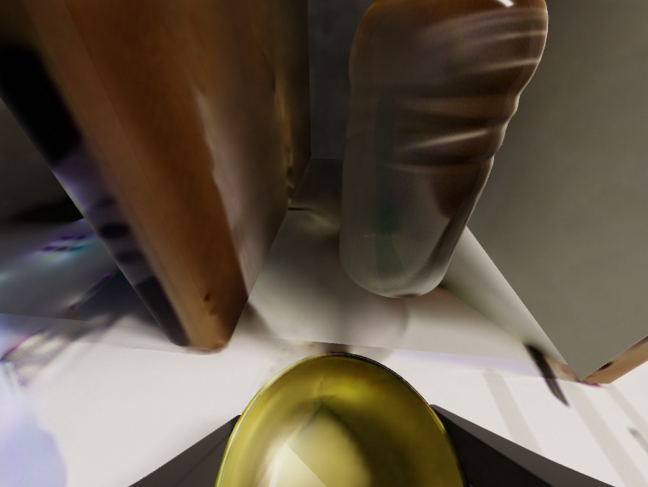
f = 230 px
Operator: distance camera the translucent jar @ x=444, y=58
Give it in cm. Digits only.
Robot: 8.5
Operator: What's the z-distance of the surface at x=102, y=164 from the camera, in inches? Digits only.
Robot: 2.7
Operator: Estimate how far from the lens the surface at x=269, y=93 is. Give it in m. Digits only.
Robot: 0.176
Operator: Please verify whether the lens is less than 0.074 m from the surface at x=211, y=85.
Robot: No.
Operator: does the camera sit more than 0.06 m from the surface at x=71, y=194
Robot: Yes.
